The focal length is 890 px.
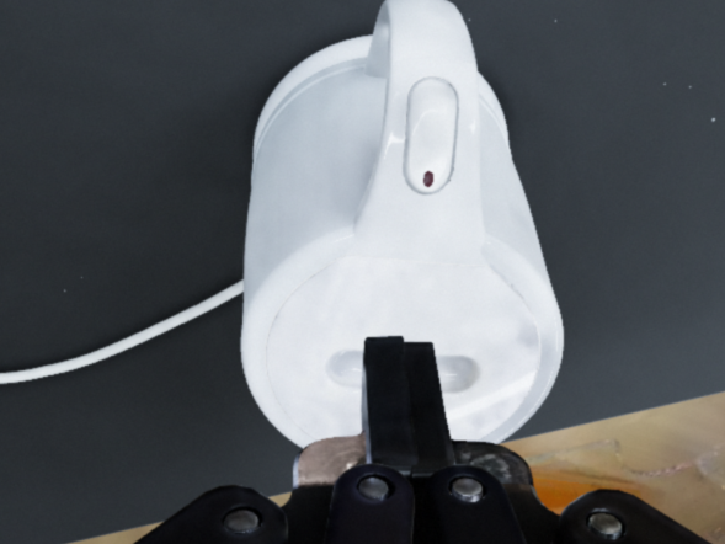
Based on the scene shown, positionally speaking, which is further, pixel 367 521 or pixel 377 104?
pixel 377 104

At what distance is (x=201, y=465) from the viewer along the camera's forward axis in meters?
0.616

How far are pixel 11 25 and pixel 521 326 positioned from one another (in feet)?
0.971

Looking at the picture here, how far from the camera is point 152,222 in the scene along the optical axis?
0.505 m

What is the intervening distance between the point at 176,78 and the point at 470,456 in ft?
1.187

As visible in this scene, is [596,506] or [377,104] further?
[377,104]

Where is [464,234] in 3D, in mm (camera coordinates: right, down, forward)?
(35, -13, 308)

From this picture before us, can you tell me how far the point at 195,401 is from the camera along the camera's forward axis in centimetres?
58.3

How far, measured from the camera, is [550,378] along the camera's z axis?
0.345 metres

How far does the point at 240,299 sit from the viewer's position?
0.538 m

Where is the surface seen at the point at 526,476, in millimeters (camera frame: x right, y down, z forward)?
(25, 31, 136)

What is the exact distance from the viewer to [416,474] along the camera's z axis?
0.133m

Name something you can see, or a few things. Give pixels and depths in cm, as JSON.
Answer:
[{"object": "white power cord", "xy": [84, 360], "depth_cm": 55.2}]

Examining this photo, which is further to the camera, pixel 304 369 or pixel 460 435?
pixel 460 435

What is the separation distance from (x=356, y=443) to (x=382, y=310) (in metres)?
0.179

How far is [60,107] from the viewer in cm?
46.4

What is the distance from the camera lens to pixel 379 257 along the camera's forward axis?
0.311m

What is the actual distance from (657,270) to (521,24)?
180 mm
